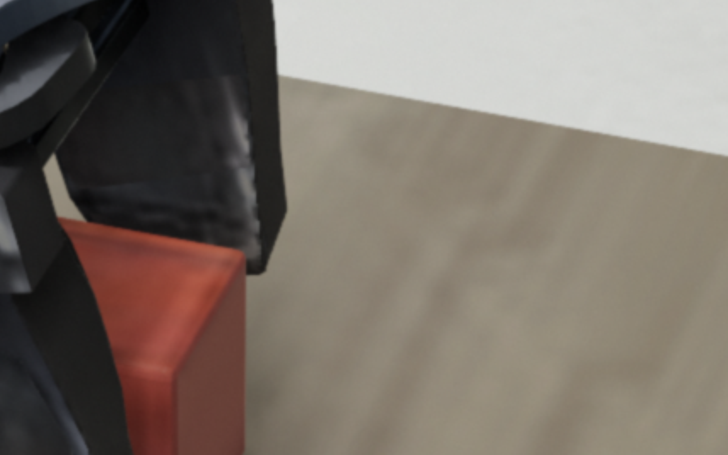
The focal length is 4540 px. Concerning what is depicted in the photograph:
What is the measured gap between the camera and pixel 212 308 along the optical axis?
554 mm

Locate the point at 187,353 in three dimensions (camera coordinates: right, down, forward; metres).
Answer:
(-0.021, 0.015, 0.546)

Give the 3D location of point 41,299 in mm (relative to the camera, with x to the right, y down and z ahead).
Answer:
(-37, 8, 517)

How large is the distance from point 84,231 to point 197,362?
0.089ft

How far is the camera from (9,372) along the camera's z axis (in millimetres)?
530

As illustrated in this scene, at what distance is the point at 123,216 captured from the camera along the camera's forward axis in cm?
58.1

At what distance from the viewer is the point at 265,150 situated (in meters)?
0.57

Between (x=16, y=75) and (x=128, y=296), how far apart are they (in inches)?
2.08

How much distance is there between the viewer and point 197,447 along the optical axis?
55.7cm

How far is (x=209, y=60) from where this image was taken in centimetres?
56.4

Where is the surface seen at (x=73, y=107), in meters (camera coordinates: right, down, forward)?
(-0.035, -0.014, 0.541)

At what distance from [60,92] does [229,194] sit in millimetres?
67

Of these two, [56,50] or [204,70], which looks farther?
[204,70]

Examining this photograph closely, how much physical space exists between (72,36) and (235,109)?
0.06m

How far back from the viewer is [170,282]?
1.829 ft

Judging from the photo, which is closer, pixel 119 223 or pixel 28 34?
pixel 28 34

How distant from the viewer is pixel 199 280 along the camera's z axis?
1.831 feet

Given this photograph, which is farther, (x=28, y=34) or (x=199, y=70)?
(x=199, y=70)

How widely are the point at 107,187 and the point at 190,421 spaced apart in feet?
0.14

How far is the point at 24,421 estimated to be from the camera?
1.756 ft
